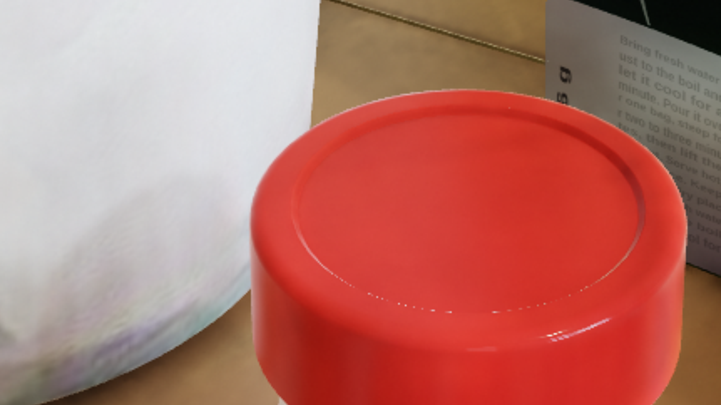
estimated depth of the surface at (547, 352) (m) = 0.286
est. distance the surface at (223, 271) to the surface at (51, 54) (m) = 0.079
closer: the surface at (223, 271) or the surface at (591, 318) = surface at (591, 318)
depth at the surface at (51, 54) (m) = 0.425
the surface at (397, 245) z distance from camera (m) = 0.300
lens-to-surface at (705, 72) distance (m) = 0.479
